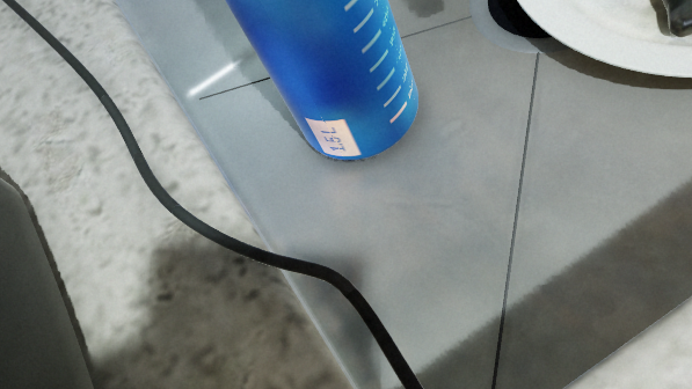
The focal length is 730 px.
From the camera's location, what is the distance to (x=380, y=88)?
455 mm

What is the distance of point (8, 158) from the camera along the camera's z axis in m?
0.371

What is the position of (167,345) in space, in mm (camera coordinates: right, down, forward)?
(-70, 60, 287)

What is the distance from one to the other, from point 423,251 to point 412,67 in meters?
0.153

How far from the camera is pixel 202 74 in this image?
1.933ft

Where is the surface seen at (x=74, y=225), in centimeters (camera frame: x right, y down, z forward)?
(-12.4, 1.4, 33.4)

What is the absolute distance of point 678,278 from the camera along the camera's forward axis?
0.406 m

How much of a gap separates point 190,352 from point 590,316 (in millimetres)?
236

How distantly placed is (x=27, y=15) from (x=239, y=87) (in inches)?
7.60

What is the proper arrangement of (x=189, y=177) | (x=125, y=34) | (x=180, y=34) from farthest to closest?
(x=180, y=34) > (x=125, y=34) > (x=189, y=177)

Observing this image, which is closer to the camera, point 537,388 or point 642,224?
point 537,388

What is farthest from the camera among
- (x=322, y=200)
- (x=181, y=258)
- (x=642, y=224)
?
(x=322, y=200)

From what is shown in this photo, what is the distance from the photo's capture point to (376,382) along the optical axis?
1.397 feet

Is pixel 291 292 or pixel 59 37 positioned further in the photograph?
pixel 59 37

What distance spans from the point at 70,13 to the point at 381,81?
0.613ft

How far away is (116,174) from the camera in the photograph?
1.125 feet

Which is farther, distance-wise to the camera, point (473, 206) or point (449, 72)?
point (449, 72)

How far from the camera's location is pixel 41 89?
0.391 meters

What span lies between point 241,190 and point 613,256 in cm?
25.5

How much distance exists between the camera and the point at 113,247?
32.1cm

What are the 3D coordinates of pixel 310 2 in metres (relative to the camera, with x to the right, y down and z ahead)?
(-0.019, -0.101, 0.382)

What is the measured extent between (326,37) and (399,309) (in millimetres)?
169

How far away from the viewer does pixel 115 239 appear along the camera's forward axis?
0.323 m
